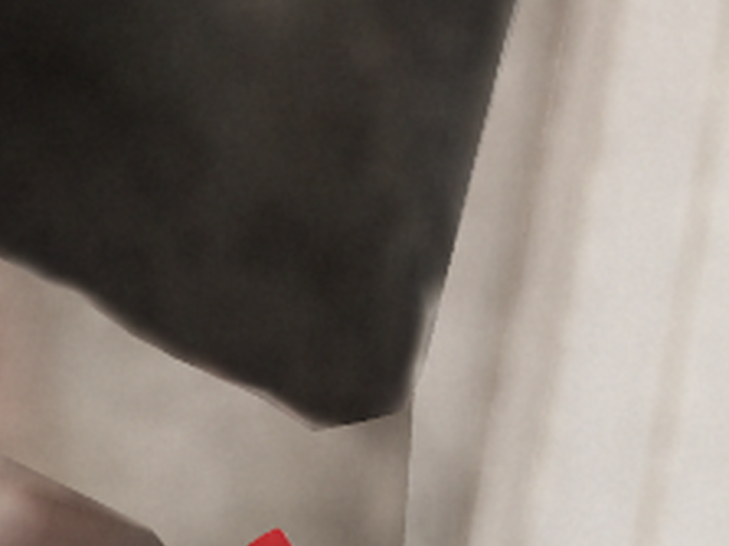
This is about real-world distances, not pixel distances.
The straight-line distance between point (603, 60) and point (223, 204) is 11 centimetres.
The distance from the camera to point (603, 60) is 20 centimetres.
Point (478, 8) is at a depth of 9 centimetres.
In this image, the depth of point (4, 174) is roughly 9 centimetres.
